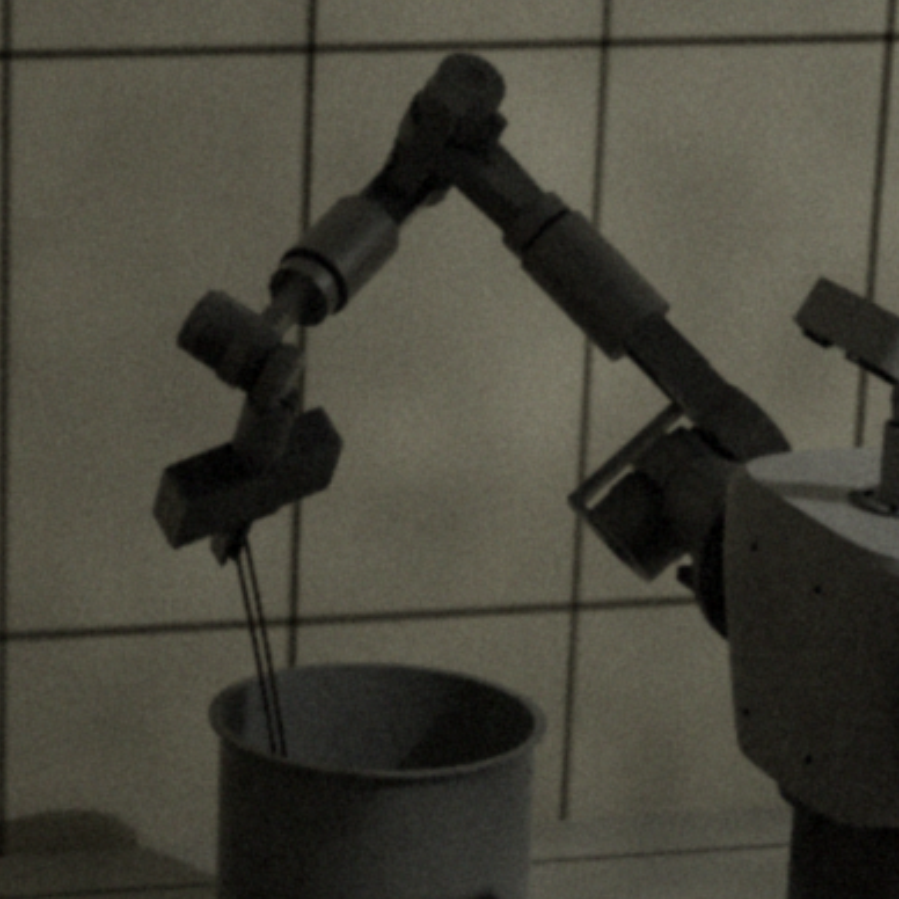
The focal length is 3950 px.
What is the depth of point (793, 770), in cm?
312.1
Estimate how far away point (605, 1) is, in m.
4.106
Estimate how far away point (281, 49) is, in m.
4.042
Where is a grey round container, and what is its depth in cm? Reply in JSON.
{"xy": [360, 858], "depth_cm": 372.6}
